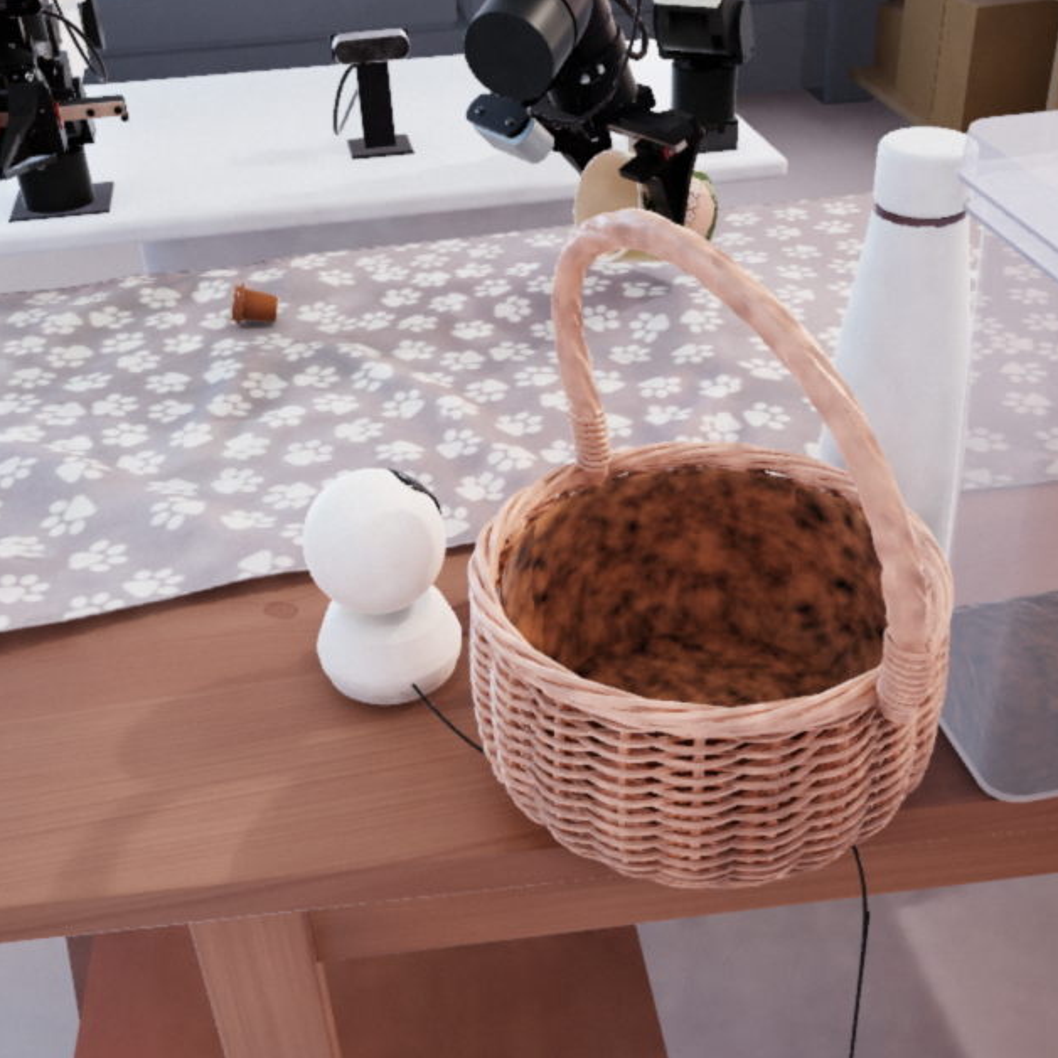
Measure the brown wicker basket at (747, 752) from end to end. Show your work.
Actual size ≈ 23.1 cm
Opposite edges: (635, 877), (798, 321)
Apparent size = sqrt((798 - 635)^2 + (877 - 321)^2) = 579 px
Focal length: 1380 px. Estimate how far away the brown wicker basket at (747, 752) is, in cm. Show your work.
Distance from the camera = focal length * actual size / apparent size = 1380 * 23.1 / 579 = 55.1 cm
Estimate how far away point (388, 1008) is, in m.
0.87
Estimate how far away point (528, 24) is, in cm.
84.2
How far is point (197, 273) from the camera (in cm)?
112.6
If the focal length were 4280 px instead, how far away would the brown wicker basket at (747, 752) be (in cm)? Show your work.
Distance from the camera = focal length * actual size / apparent size = 4280 * 23.1 / 579 = 170.8 cm
